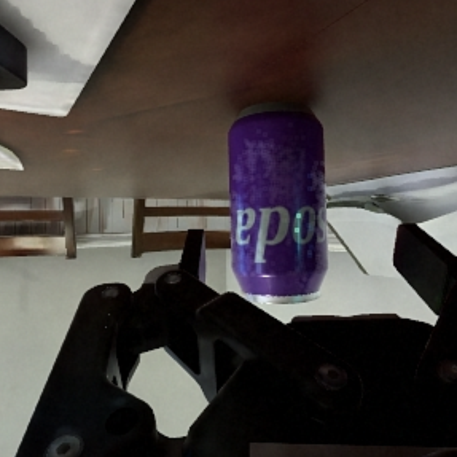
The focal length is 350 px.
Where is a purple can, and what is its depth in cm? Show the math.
Position in the image: (295, 187)
Endpoints: (275, 102), (281, 303)
Span in the image = sqrt((281 - 275)**2 + (303 - 102)**2) = 201 px
Physical span ~ 12.4 cm
Distance = focal length * physical span / span in the image = 350 * 12.4 / 201 = 21.6 cm
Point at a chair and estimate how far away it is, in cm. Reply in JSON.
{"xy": [5, 247], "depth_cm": 124.7}
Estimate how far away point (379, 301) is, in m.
1.020
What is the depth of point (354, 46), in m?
0.155
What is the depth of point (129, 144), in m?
0.328
